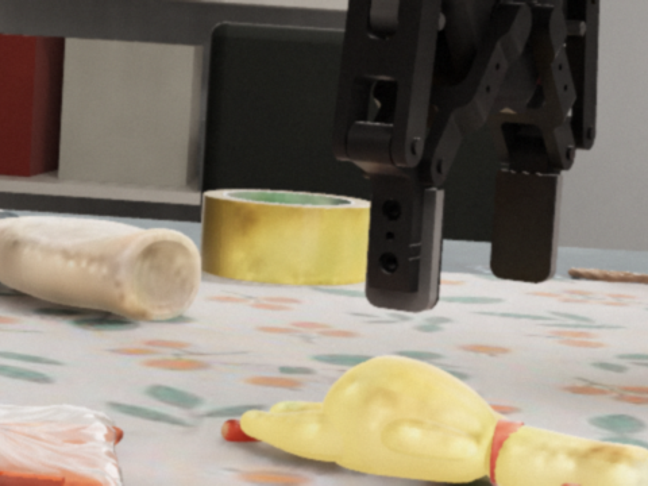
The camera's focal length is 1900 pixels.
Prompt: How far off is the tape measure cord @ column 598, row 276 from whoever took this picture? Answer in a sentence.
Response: In this image, the depth of the tape measure cord @ column 598, row 276 is roughly 1178 millimeters.

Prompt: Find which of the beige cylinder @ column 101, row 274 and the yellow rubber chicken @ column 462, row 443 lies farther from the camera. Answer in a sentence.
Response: Out of the beige cylinder @ column 101, row 274 and the yellow rubber chicken @ column 462, row 443, the one further from the camera is the beige cylinder.

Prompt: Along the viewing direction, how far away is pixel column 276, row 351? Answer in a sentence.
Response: Pixel column 276, row 351 lies at roughly 838 millimeters from the camera.

